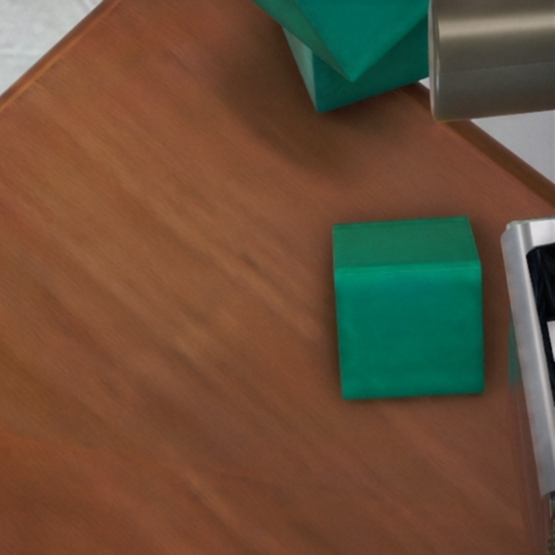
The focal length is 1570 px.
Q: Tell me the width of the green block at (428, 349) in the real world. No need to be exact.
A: 3 cm.
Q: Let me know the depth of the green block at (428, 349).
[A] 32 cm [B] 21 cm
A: A
